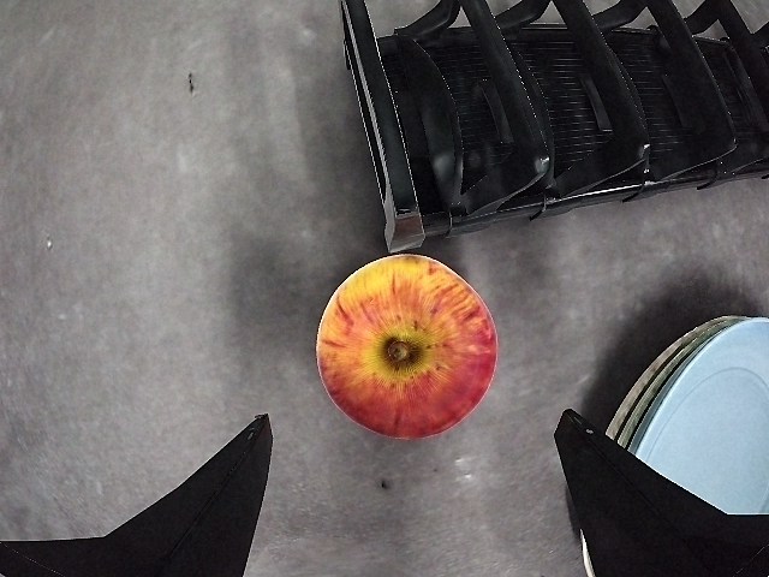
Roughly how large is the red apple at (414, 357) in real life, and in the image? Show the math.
Physical span ≈ 6.2 cm
Opposite edges: (341, 283), (469, 412)
Apparent span = √((469 - 341)² + (412 - 283)²) = 182 px
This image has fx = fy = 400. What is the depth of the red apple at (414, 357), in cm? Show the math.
Depth = focal length × physical span / apparent span = 400 × 6.2 / 182 = 13.6 cm
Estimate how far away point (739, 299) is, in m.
0.195
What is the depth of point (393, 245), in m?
0.174
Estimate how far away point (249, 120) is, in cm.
19.9
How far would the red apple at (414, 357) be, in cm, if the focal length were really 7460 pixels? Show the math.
Depth = focal length × physical span / apparent span = 7460 × 6.2 / 182 = 254.1 cm
